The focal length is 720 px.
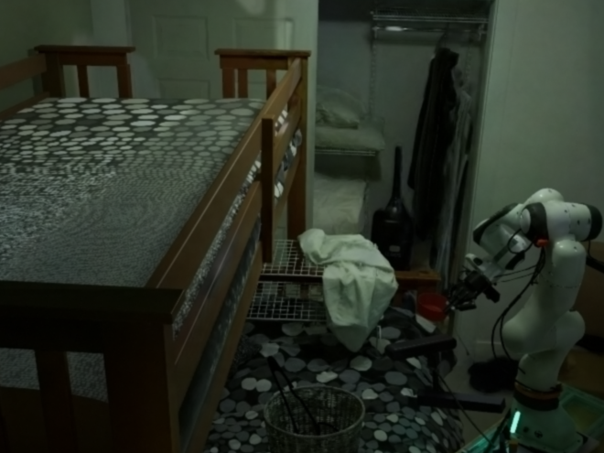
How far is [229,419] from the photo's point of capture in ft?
7.62

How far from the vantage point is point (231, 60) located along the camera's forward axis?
2754mm

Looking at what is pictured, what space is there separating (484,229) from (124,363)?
169.3cm

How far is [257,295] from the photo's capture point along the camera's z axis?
2962 millimetres

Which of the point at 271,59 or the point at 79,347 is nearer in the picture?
the point at 79,347

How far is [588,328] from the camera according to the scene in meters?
3.44

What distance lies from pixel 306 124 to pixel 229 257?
150.3 cm

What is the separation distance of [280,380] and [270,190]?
94.6 cm

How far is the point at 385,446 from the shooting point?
7.221 ft

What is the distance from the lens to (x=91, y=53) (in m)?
2.79

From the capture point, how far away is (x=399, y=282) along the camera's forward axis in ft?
9.92

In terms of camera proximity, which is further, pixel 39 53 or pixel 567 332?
pixel 39 53

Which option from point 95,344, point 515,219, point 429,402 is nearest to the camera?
point 95,344

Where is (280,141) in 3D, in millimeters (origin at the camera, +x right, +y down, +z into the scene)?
(-65, -256, 2166)

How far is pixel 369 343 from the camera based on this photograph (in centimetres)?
275.1

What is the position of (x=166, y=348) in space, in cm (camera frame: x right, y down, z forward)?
(-15.9, 14.2, 84.0)

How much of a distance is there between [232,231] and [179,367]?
0.49 meters
